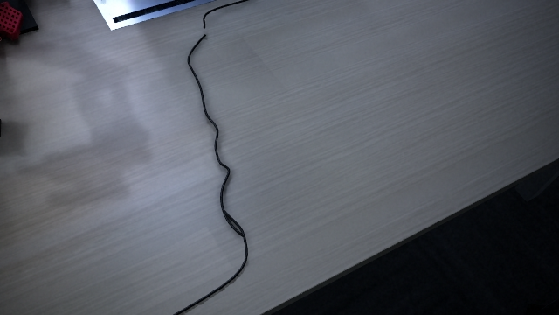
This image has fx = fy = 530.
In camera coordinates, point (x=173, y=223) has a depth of 0.77 metres.
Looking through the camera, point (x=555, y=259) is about 1.66 metres away.
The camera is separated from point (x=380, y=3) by 1.10 metres.
